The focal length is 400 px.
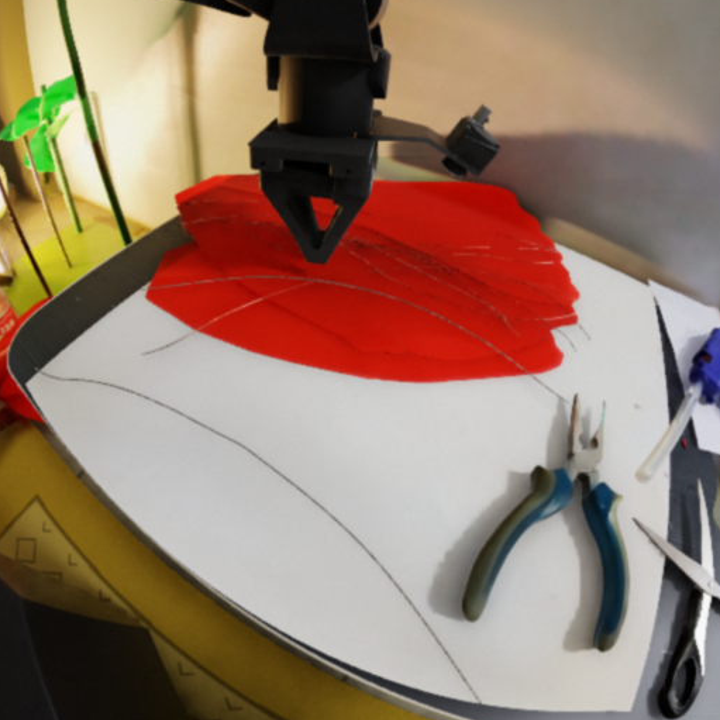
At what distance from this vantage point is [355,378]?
240mm

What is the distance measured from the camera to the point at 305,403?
0.738 ft

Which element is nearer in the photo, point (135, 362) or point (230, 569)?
point (230, 569)

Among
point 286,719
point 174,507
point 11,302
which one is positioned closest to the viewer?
point 174,507

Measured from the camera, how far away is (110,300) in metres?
0.27

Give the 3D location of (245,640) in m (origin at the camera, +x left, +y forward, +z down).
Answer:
(0.114, 0.324, 0.290)

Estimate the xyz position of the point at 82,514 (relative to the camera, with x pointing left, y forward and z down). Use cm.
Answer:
(33.4, 37.5, 19.9)

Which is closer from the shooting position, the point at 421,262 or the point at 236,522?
the point at 236,522

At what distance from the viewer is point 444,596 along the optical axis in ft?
0.53

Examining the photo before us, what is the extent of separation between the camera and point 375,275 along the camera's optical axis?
30.0 centimetres

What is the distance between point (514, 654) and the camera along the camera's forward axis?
0.14 m

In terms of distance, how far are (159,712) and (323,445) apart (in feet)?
0.93

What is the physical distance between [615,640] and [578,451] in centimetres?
11.0

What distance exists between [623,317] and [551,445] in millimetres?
178

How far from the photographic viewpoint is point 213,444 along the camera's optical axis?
0.659 ft

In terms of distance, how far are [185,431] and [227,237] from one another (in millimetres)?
188

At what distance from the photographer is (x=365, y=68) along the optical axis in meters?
0.17
